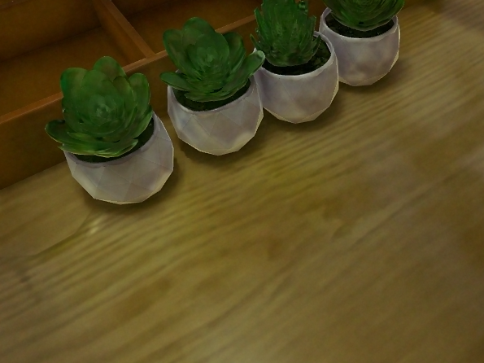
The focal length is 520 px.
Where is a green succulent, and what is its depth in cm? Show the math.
Position in the image: (127, 139)
Opposite edges: (81, 68), (134, 202)
Span in the image = √((134 - 81)² + (202 - 68)²) = 144 px
True span ≈ 8.6 cm
Depth = focal length × true span / span in the image = 520 × 8.6 / 144 = 31.1 cm
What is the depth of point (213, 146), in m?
0.343
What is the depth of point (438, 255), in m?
0.304
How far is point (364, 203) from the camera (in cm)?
33.1
